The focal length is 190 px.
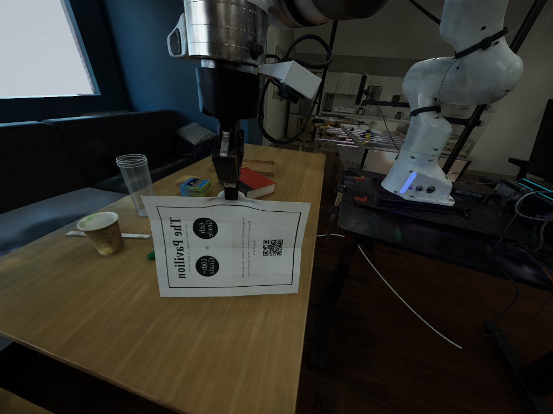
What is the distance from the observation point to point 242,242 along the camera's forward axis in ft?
1.213

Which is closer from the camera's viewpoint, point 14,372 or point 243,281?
point 243,281

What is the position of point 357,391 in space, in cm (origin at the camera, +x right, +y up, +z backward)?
(37.4, -84.9, -88.1)

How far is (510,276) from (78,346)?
0.890 metres

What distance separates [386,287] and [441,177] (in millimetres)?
1079

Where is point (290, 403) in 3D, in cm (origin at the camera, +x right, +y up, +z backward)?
(2.1, -29.9, -29.1)

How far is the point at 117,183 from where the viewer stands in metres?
1.511

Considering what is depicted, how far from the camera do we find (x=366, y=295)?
4.322ft

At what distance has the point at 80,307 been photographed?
38.8 centimetres

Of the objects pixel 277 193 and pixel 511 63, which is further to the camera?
pixel 277 193

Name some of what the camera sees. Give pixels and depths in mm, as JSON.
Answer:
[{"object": "white paper", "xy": [187, 246], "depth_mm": 359}, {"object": "clear plastic container", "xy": [128, 165], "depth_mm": 561}, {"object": "brown paper cup", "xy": [108, 227], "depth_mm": 471}]

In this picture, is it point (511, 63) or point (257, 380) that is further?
point (511, 63)

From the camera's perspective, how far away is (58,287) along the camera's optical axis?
42.1cm

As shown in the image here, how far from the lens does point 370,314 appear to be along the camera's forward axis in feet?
3.945

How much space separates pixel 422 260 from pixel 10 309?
222.2cm

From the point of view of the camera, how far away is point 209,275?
37.6 centimetres

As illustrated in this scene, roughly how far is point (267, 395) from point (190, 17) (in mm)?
493

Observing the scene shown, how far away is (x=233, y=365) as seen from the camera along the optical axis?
1.067ft
